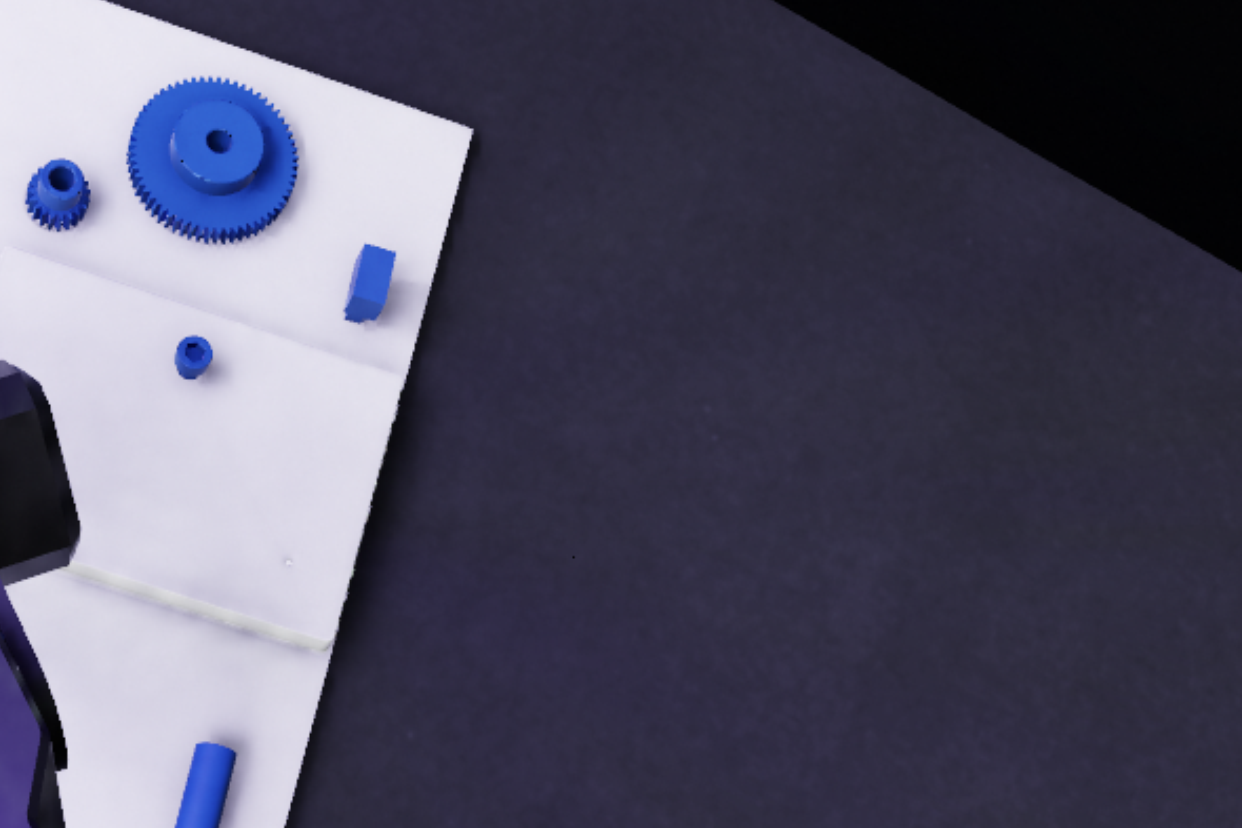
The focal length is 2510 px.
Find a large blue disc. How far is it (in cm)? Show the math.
Location: (226, 154)
Opposite edges: (128, 139), (296, 181)
Size in pixels = √((296 − 128)² + (181 − 139)²) = 173 px
Actual size ≈ 6.3 cm
Depth = focal length × actual size / size in pixels = 2510 × 6.3 / 173 = 91.4 cm
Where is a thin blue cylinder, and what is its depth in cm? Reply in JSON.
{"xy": [213, 791], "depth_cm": 85.7}
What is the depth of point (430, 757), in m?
0.90
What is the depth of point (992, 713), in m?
0.95
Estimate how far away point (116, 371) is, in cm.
88.5
